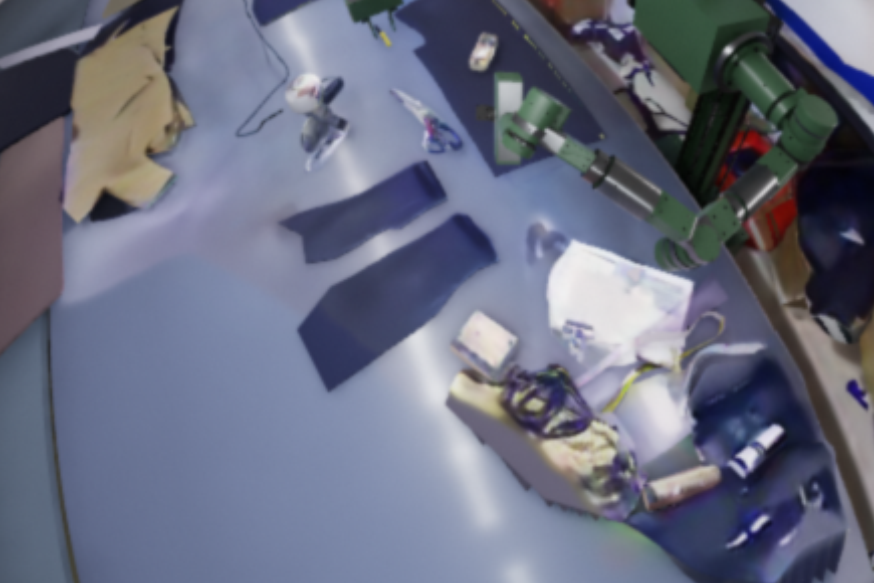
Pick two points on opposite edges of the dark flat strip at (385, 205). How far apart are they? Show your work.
Actual size: about 35.4 cm
Endpoints: (303, 241), (439, 183)
Size in the image = sqrt((439 - 303)^2 + (241 - 183)^2) = 148 px
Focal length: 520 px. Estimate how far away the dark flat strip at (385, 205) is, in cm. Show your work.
Distance = focal length * actual size / size in the image = 520 * 35.4 / 148 = 124.4 cm
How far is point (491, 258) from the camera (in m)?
1.10
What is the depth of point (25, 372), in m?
1.32
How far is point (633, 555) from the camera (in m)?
0.83
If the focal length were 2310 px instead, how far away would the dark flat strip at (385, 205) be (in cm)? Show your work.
Distance = focal length * actual size / size in the image = 2310 * 35.4 / 148 = 552.5 cm
